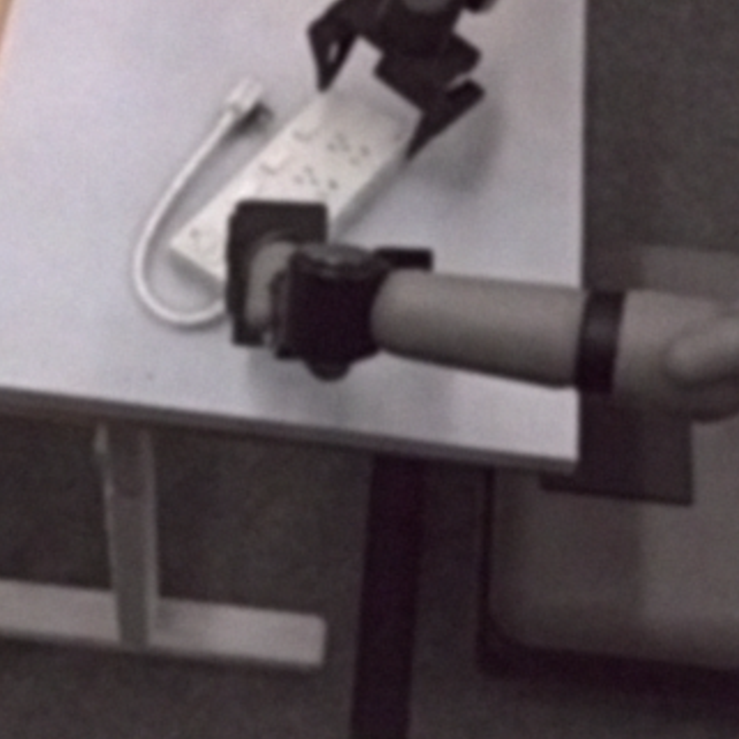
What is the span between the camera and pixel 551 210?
1442 mm

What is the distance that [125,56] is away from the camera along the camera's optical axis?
1495mm

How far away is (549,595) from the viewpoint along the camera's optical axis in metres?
1.72

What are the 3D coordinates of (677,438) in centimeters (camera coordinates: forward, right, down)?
(181.1, 30.7, 6.8)

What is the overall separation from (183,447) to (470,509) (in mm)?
328

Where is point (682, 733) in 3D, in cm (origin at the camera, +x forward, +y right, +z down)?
(187.6, 32.0, 37.2)

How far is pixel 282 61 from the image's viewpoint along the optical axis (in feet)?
4.94

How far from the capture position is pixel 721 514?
1.78 meters

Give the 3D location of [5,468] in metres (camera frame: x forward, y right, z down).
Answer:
(1.970, -0.405, 0.110)

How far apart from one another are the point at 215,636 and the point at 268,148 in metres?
0.62

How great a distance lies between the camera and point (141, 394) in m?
1.31

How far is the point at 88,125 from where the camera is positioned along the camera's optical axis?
57.13 inches

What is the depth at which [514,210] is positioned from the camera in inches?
56.64

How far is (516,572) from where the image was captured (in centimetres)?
173.0

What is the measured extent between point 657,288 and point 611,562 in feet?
1.10

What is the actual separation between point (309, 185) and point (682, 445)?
583 mm
